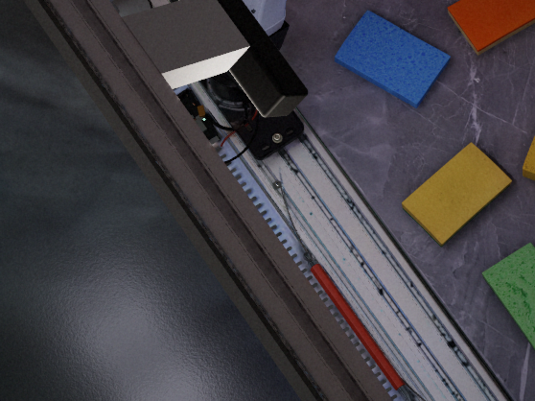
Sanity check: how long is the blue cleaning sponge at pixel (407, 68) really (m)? 0.12 metres
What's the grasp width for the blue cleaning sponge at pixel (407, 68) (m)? 0.08 metres
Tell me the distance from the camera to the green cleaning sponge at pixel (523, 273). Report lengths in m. 2.90 metres
